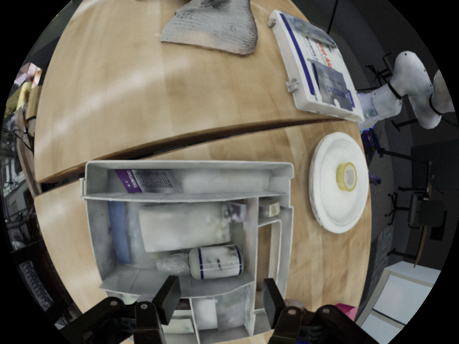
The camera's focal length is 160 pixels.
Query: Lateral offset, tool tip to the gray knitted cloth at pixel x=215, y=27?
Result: Left by 1.4 centimetres
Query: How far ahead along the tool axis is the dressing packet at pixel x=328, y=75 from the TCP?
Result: Around 7.2 centimetres
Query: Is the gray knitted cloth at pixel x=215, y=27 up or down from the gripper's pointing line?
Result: Up
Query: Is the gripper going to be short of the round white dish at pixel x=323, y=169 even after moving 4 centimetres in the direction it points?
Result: Yes
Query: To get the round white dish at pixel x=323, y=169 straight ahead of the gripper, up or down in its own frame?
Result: Up
